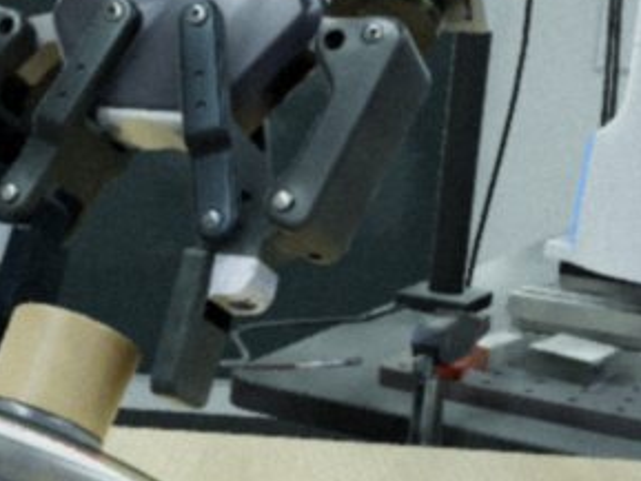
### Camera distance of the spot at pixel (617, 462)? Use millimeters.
514

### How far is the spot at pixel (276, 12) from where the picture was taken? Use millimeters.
296

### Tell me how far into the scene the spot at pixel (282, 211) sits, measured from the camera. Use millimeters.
272

